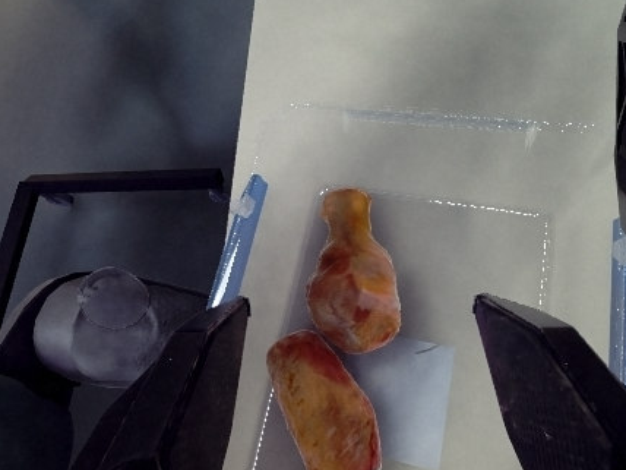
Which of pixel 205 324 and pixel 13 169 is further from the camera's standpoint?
pixel 13 169

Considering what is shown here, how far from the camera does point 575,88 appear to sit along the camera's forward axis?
19.5cm

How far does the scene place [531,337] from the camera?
69 millimetres

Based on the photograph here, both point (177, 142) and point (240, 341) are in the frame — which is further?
point (177, 142)

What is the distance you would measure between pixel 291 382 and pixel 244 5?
1.491m

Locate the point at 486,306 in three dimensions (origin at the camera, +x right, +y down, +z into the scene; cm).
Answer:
(4.0, 1.7, 9.1)

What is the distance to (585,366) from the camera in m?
0.060

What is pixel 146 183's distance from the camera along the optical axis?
105.8cm

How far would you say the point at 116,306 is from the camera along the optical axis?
0.330 metres

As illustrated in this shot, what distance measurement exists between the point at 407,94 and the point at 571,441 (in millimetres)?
192

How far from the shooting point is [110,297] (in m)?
0.328

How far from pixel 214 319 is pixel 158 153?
4.266 feet

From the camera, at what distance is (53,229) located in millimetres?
1274

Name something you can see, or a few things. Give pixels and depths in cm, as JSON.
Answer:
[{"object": "curved orange-brown food", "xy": [318, 400], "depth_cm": 15.2}]

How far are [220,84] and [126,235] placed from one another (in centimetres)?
54.2

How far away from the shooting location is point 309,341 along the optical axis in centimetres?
16.3

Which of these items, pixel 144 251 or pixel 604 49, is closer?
pixel 604 49

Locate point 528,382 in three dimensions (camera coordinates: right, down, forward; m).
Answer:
(0.039, 0.027, 0.070)
